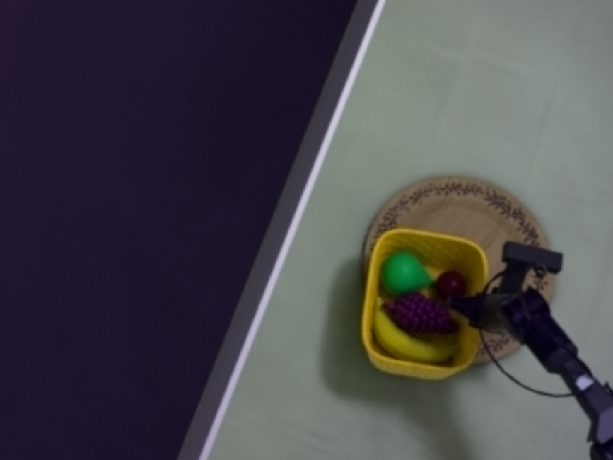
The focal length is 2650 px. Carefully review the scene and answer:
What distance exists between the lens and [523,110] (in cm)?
435.9

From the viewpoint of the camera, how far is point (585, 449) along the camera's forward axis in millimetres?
4202

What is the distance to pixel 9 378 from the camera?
15.863 feet

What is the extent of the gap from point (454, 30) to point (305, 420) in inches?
28.15

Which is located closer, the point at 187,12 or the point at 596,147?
the point at 596,147

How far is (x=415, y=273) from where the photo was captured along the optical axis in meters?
4.136

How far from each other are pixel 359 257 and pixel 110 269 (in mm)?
829

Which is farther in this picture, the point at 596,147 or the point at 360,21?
the point at 596,147

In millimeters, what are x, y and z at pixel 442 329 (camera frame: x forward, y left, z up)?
(4137, -212, -155)

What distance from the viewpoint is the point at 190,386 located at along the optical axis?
488.9 centimetres

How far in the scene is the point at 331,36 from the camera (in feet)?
16.888

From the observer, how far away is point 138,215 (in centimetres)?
497.1

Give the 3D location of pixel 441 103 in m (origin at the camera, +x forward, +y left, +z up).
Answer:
(4.337, -0.221, 0.206)

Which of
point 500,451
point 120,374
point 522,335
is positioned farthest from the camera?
point 120,374

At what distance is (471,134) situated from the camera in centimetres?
433.0

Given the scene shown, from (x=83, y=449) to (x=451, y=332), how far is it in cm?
95.3

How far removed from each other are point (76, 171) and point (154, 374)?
0.415 metres
